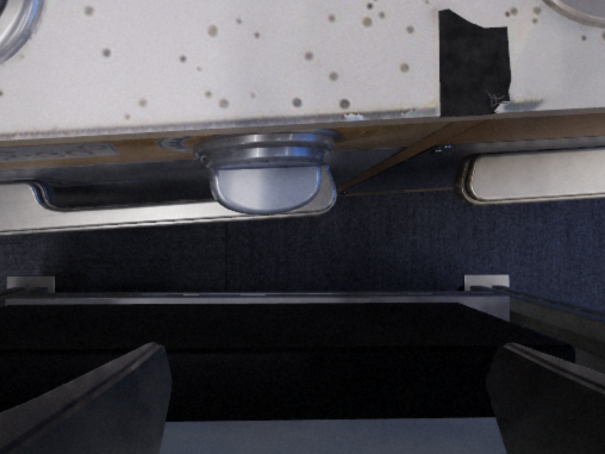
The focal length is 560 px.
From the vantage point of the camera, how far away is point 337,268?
74.1cm

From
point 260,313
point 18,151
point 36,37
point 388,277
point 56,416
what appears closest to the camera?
point 56,416

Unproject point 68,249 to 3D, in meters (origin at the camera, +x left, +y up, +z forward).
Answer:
(0.301, -0.029, 0.717)

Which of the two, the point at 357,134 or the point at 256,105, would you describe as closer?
the point at 256,105

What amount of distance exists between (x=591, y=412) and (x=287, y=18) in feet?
0.47

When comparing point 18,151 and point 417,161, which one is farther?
point 417,161

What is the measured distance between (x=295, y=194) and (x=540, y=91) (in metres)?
0.10

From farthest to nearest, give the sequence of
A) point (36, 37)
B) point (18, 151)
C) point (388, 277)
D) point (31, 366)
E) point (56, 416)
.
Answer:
point (388, 277)
point (31, 366)
point (18, 151)
point (36, 37)
point (56, 416)

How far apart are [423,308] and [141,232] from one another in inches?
15.27

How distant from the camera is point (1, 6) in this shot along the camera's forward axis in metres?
0.17

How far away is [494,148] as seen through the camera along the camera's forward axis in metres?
0.31

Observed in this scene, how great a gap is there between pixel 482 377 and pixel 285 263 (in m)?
0.42

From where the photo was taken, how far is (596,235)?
76.4 centimetres

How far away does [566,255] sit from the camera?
2.498 ft

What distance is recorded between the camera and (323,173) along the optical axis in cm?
31.6

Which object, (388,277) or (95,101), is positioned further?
(388,277)

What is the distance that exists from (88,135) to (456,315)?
1.207 feet

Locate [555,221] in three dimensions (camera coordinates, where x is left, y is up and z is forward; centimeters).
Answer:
(-33.8, 0.8, 76.1)

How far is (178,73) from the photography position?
0.17m

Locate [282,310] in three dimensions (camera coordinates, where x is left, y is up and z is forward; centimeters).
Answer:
(1.7, -7.2, 49.2)

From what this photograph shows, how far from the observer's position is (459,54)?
18.0 centimetres

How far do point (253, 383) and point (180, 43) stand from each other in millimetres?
220

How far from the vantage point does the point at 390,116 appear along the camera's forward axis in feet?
0.59
